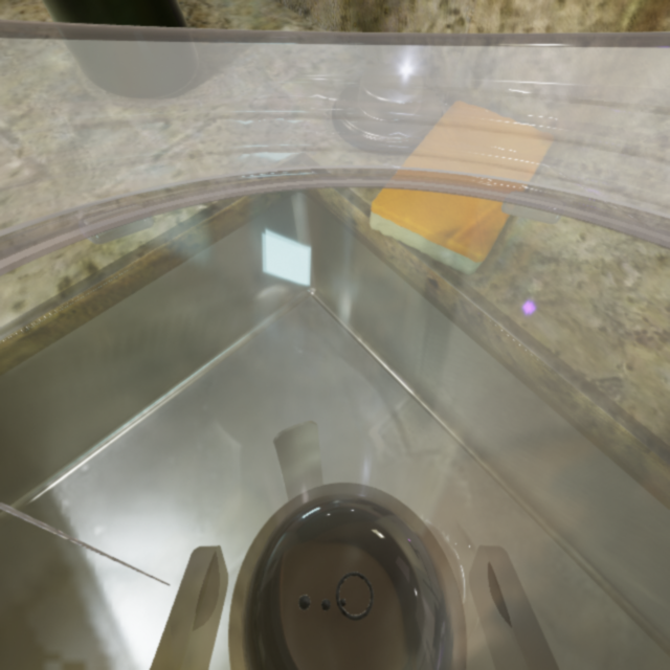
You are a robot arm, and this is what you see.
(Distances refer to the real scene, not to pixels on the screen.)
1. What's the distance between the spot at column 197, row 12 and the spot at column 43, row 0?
~13.8 cm
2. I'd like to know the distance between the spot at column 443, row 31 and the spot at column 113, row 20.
~21.4 cm
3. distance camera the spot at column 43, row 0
~20.8 cm
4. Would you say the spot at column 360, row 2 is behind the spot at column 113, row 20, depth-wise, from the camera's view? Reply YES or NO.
YES
